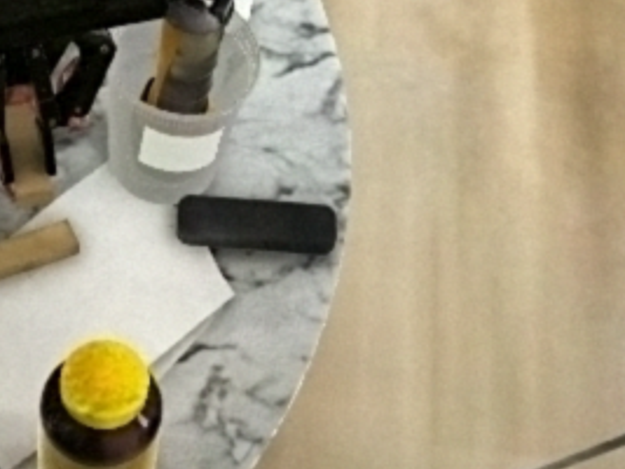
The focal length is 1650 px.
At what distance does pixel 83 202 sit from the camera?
1275 mm

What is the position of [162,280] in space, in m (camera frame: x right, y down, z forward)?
(-0.114, 0.035, 1.247)

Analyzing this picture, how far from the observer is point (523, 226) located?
2247 millimetres

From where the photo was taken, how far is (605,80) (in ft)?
7.875

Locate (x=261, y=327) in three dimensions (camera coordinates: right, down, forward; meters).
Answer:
(-0.039, 0.070, 1.248)

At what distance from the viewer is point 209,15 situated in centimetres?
114.2

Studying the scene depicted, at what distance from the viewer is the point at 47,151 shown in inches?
43.30

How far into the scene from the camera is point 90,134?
1.313 metres

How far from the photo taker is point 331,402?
2.062m

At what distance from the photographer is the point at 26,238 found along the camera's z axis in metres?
1.234

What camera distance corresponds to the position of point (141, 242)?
126.2cm

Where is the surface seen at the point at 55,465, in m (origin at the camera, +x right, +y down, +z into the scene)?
(-0.169, 0.152, 1.069)
